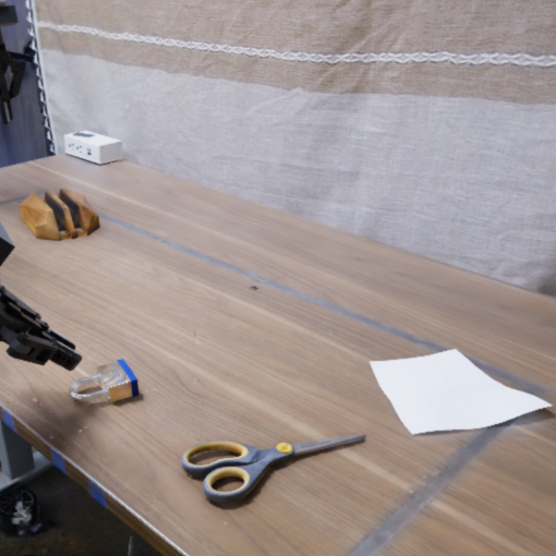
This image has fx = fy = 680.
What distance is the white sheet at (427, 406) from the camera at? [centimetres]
The white sheet at (427, 406) sits about 79.7 centimeters away.
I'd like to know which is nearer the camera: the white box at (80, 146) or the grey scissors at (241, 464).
The grey scissors is closest.
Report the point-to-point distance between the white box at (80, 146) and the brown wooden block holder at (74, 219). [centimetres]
Estimated: 42.7 centimeters.
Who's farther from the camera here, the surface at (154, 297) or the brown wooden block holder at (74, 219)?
Looks like the brown wooden block holder at (74, 219).
